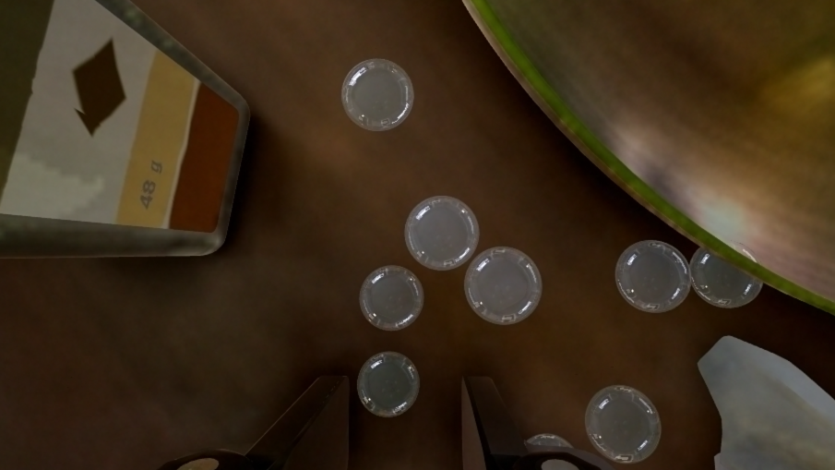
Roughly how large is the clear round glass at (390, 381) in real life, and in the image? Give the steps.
Actual span ≈ 1.5 cm
Opposite edges: (365, 407), (411, 361)
Span in the image = √((411 - 365)² + (407 - 361)²) = 65 px
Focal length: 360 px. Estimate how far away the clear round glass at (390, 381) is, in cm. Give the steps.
Distance = focal length × actual span / span in the image = 360 × 1.5 / 65 = 8.3 cm
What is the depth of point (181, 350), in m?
0.092
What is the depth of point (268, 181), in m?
0.096
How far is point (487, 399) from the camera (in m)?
0.069
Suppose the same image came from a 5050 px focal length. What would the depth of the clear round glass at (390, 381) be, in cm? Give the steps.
Distance = focal length × actual span / span in the image = 5050 × 1.5 / 65 = 116.5 cm
